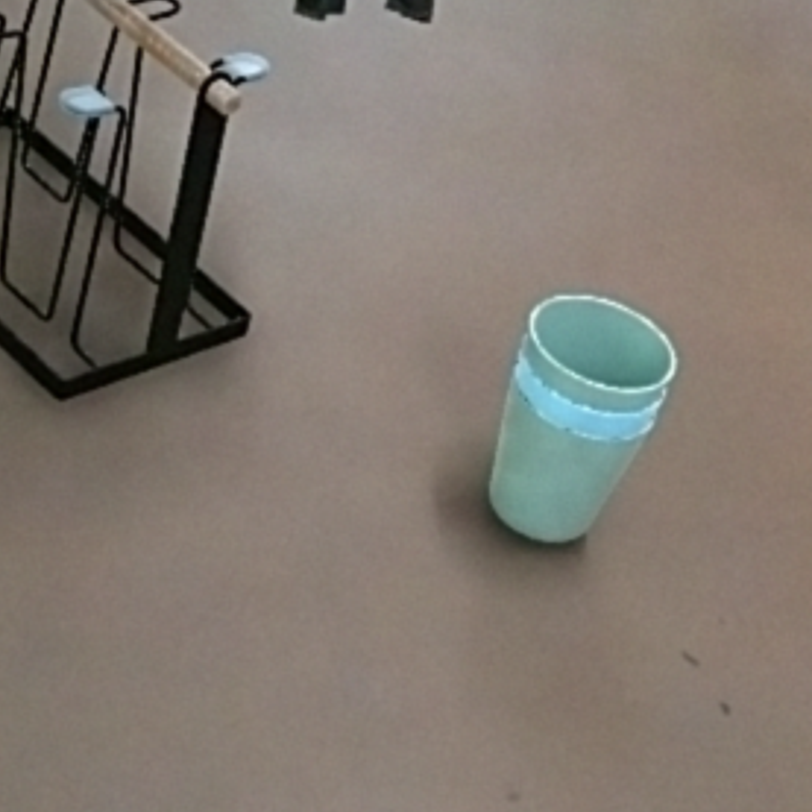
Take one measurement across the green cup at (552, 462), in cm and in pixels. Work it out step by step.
Real span ≈ 6.3 cm
Opposite edges: (498, 444), (614, 483)
Span in pixels = sqrt((614 - 498)^2 + (483 - 444)^2) = 122 px
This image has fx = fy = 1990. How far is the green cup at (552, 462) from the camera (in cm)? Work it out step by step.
Distance = focal length * real span / span in pixels = 1990 * 6.3 / 122 = 102.8 cm
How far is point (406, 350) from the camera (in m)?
1.142
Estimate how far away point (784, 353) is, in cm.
126.7
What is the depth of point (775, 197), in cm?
143.1
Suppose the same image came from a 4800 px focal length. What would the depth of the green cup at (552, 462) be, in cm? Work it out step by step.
Distance = focal length * real span / span in pixels = 4800 * 6.3 / 122 = 247.9 cm
